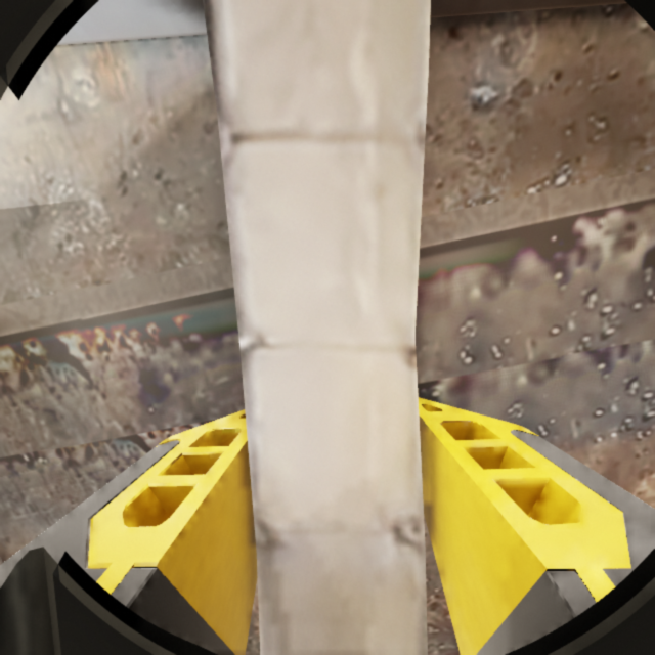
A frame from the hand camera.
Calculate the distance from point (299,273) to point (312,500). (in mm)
62 millimetres
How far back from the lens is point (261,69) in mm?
53 millimetres
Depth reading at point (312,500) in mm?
66 millimetres
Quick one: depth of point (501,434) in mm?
63 millimetres
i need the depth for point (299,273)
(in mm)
60 millimetres
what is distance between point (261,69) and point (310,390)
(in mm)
76 millimetres
